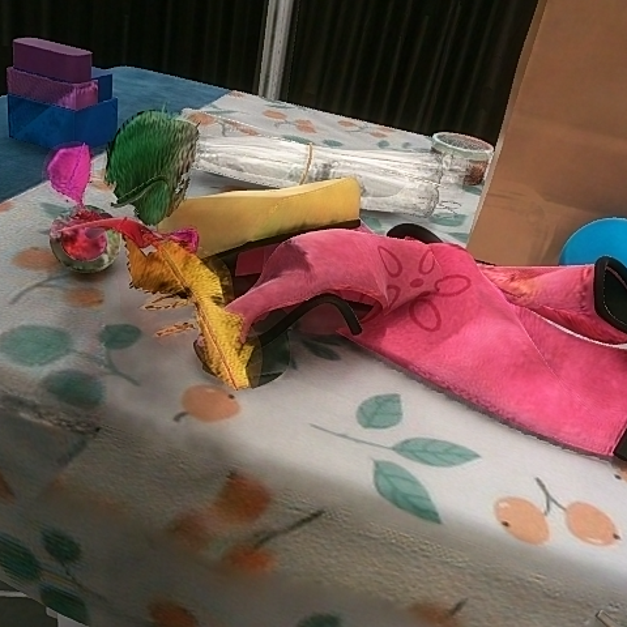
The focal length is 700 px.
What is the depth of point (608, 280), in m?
0.347
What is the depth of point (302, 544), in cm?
28.3
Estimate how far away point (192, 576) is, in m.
0.318
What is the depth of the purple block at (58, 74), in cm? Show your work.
True size ≈ 6.4 cm
Edges: (13, 63), (97, 84)
Apparent size = √((97 - 13)² + (84 - 63)²) = 87 px
Distance = focal length · true size / apparent size = 700 · 6.4 / 87 = 51.5 cm
